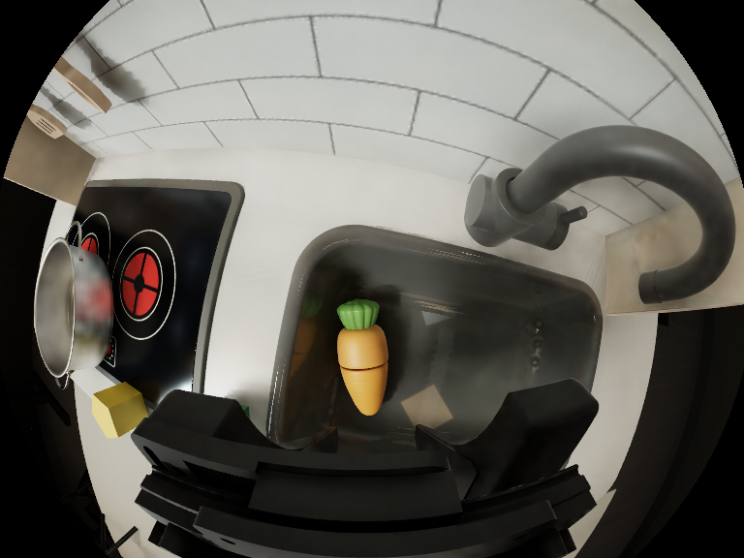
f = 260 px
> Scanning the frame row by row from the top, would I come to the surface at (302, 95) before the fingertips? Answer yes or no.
Yes.
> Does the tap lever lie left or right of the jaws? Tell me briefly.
Pretty sure it's right.
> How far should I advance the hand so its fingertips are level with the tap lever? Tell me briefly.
Around 1.2in to go.
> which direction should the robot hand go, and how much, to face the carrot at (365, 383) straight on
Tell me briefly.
Move 0.3in to the left and 0.2in up.
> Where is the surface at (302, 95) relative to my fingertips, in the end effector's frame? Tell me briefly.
Shift 1.6in to the left, 7.4in up and 1.6in forward.
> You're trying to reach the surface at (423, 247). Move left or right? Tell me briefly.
Should be right.
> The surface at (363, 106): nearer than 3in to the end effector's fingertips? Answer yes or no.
no
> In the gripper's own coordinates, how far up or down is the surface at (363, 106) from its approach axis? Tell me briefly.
It's 7.1in up in the gripper's frame.
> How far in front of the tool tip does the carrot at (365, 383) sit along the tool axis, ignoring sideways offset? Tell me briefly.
Something like 1.6in.
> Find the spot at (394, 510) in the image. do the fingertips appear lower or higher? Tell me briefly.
In the image, the fingertips appear higher than the spot at (394, 510).
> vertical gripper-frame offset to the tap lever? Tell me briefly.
That's 4.3in up, gripper frame.
